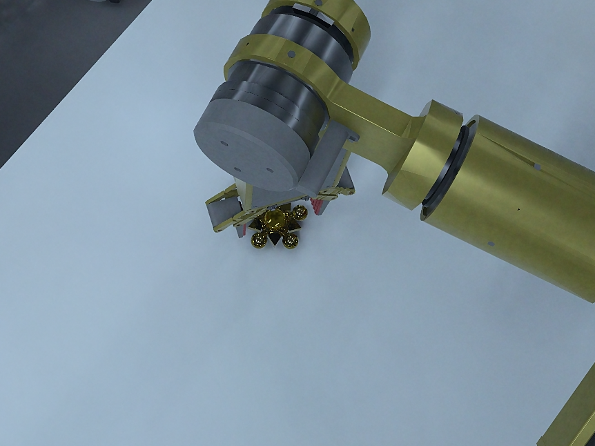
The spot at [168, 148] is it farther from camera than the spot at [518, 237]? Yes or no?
Yes

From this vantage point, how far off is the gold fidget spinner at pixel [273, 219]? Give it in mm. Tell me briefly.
Maybe 695 millimetres.

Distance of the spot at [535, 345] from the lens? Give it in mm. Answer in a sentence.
The depth is 689 millimetres.

